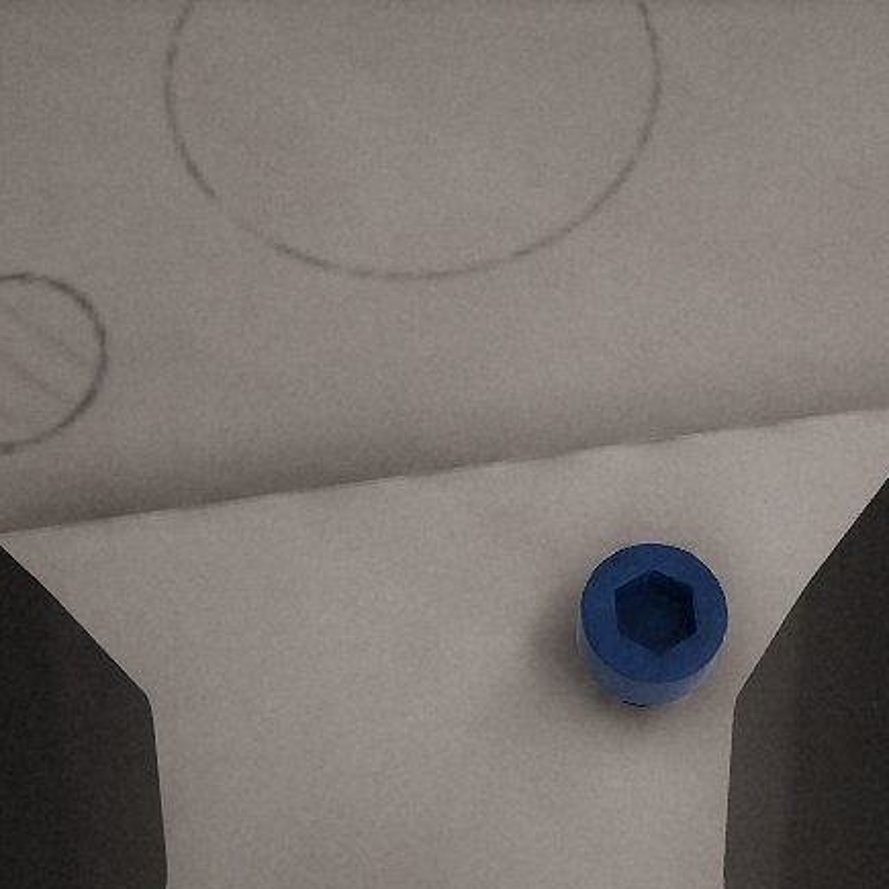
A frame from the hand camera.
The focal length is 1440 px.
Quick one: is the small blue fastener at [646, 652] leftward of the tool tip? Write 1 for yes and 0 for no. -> 0
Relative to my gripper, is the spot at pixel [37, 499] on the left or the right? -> Left, I think.
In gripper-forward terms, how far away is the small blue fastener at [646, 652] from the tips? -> The small blue fastener at [646, 652] is 4.4 centimeters ahead.
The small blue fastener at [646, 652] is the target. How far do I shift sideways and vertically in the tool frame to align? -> Aligning the claw with the small blue fastener at [646, 652] in the gripper's frame takes 1.5 centimeters right and 1.4 centimeters down.
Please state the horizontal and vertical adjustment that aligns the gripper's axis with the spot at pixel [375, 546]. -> The sideways and vertical offset from the gripper's axis to the spot at pixel [375, 546] is 0.9 centimeters left and 1.3 centimeters down.
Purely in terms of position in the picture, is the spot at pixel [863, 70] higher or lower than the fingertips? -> The spot at pixel [863, 70] is higher in the picture.
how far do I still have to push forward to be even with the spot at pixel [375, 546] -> I'd say 6.5 centimeters.
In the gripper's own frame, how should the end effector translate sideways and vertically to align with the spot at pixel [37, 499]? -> To center the spot at pixel [37, 499] on the tool axis, the gripper moves 4.8 centimeters left and 1.5 centimeters down.
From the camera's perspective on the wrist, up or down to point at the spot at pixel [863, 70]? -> Go up to aim at the spot at pixel [863, 70].
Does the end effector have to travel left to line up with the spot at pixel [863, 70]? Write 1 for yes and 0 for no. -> 0
